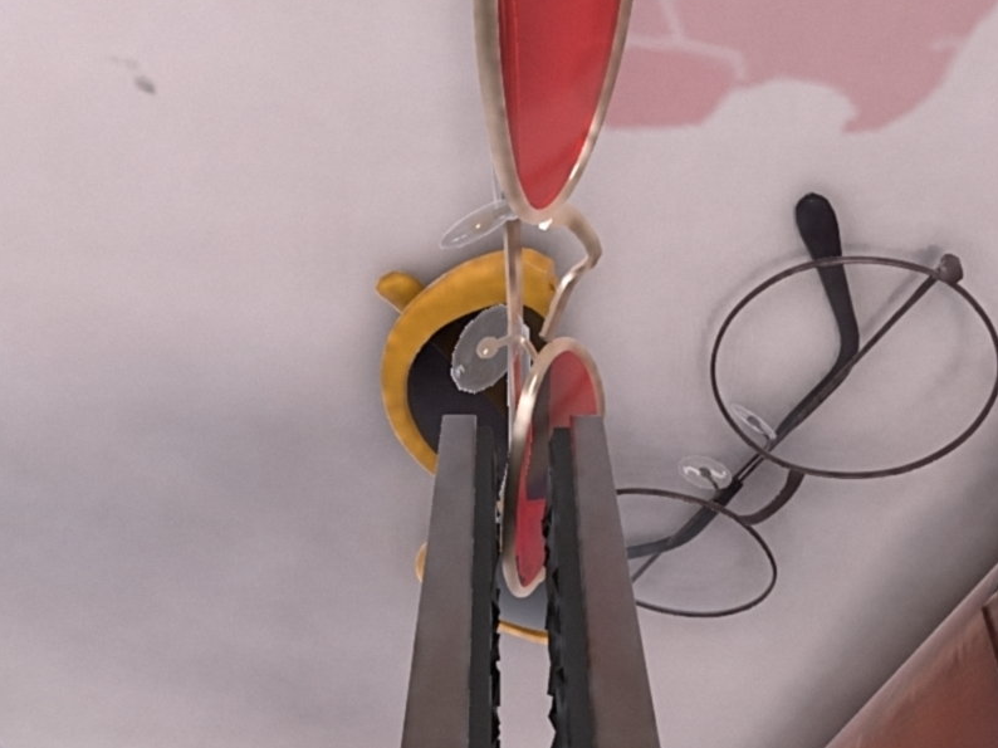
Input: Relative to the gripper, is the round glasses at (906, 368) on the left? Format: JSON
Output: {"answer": false}
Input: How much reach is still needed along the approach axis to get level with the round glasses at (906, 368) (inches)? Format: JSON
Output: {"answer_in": 1.8}
